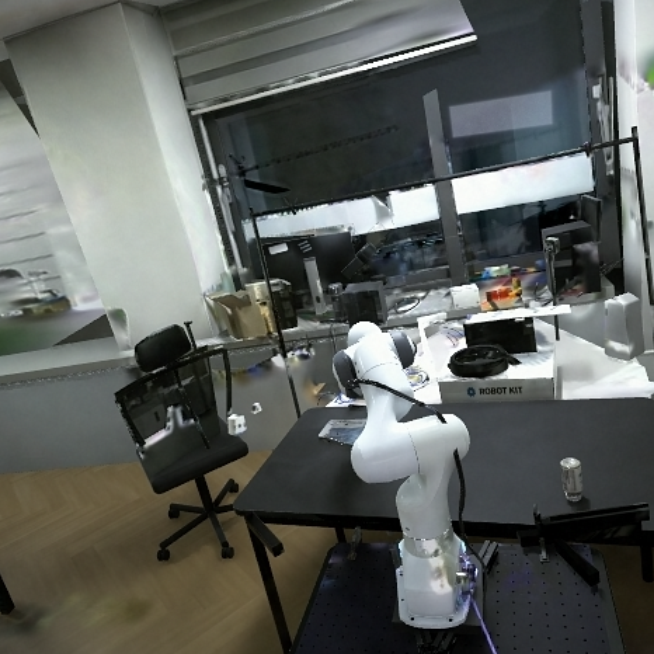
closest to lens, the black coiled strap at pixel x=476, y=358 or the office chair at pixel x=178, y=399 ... the black coiled strap
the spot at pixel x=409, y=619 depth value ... 122 cm
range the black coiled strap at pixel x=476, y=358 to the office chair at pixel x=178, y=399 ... 141 cm
